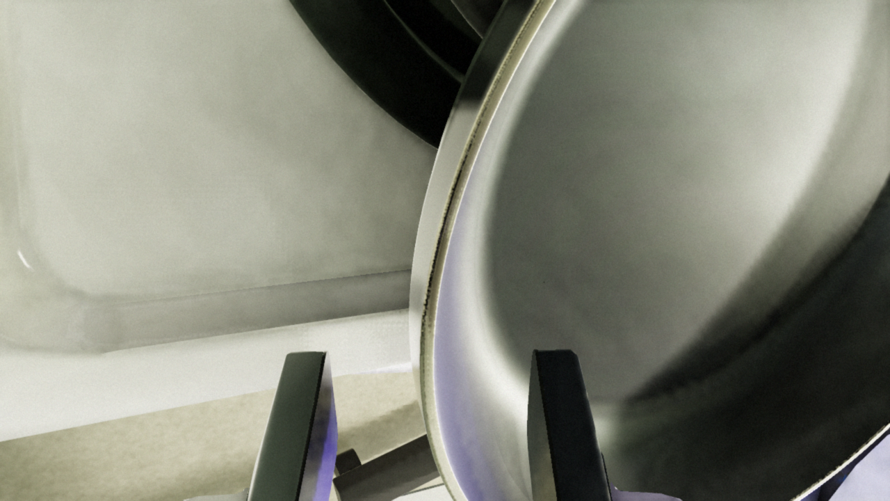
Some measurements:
Looking at this photo, what's the depth of point (197, 289)?
a) 16.5 centimeters b) 11.5 centimeters
a)

Is point (682, 147) less than 21 centimeters from where the fingers end?
a) No b) Yes
b)

Is the gripper more to the left than point (197, 289) is?
a) Yes b) No
b)

How much does the wrist need to advance for the fingertips to be even with point (49, 325) in centimetres?
1.9 centimeters

Relative to my gripper, is point (49, 325) on the left or the right?
a) left b) right
a)

